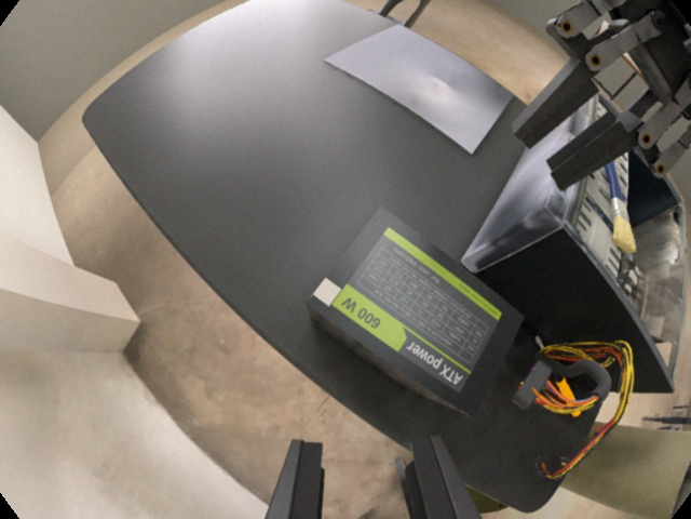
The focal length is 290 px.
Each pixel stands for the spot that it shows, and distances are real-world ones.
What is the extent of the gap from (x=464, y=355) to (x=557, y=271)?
0.157 meters

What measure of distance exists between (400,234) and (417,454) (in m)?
0.148

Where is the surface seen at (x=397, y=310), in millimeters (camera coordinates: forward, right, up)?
(188, 35, -34)

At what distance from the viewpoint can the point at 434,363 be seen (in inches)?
7.10

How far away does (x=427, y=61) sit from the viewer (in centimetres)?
49.4

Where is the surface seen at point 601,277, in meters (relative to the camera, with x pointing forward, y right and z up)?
(0.196, 0.244, -0.017)

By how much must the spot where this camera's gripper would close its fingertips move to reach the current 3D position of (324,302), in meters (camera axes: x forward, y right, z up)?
(0.087, -0.022, 0.054)

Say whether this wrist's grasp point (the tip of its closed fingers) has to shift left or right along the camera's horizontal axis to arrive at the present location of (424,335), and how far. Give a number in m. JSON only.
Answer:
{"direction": "right", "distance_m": 0.045}

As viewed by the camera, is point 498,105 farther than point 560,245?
Yes

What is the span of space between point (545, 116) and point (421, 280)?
0.436 ft

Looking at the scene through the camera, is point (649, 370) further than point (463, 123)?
No

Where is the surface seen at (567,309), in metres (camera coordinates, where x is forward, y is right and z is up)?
(0.265, 0.262, -0.059)

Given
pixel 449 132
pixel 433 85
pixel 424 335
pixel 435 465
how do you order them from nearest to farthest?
1. pixel 435 465
2. pixel 424 335
3. pixel 449 132
4. pixel 433 85

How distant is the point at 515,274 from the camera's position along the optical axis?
298 millimetres

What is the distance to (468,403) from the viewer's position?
0.174m

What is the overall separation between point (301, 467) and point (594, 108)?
548 mm

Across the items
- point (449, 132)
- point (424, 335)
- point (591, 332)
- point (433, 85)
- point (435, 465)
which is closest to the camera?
point (435, 465)

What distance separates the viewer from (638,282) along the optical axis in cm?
35.1

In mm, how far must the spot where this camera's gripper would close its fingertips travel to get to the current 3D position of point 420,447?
24

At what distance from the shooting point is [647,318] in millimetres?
289

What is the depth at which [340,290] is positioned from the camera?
18.8 centimetres

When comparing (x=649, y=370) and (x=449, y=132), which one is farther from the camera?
(x=449, y=132)

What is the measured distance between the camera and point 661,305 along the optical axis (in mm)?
268

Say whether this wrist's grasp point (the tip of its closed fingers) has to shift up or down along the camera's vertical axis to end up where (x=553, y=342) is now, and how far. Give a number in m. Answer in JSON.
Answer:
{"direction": "down", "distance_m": 0.038}

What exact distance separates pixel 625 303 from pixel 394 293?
0.821 feet

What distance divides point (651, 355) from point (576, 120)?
30.5 centimetres

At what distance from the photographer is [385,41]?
0.502m
